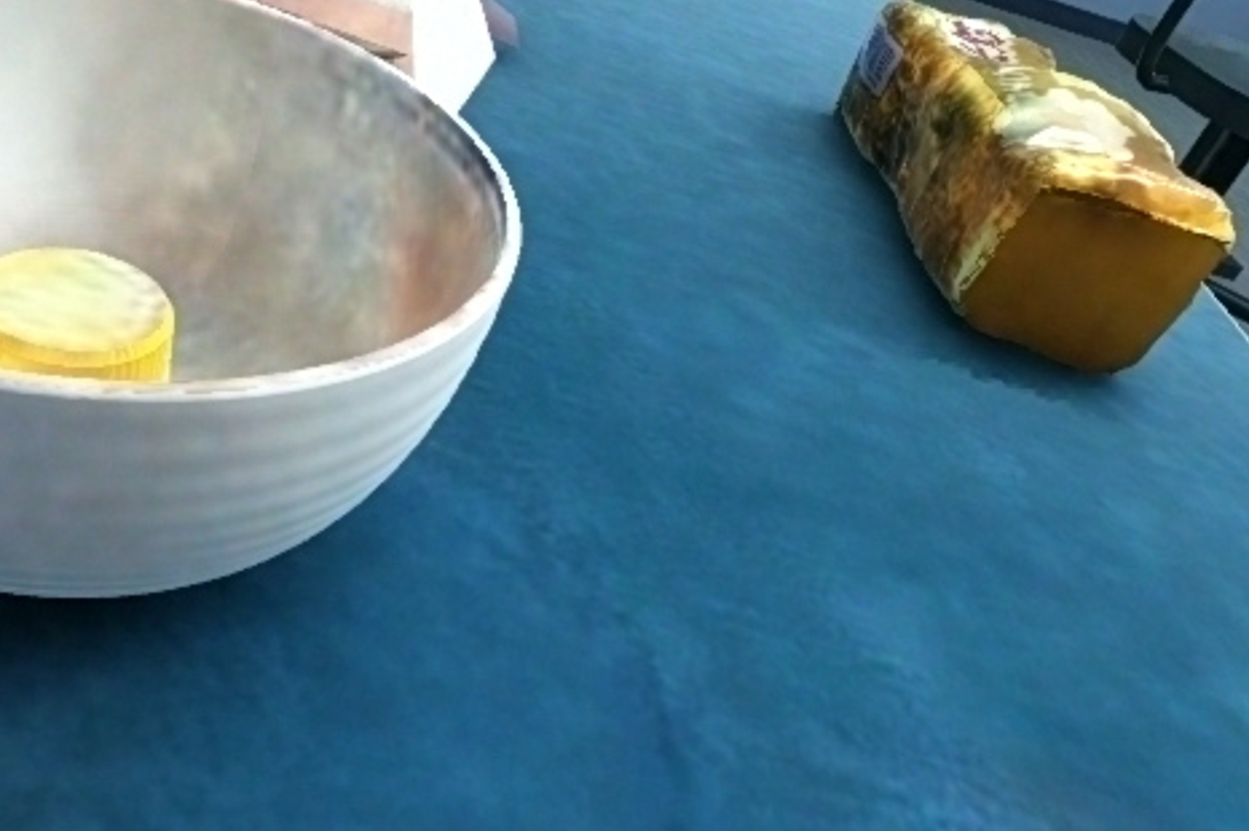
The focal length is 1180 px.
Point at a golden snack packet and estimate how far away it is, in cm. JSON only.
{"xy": [1043, 231], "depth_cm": 29.5}
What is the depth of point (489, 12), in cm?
36.7
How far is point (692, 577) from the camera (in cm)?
20.8
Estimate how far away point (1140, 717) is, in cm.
21.3
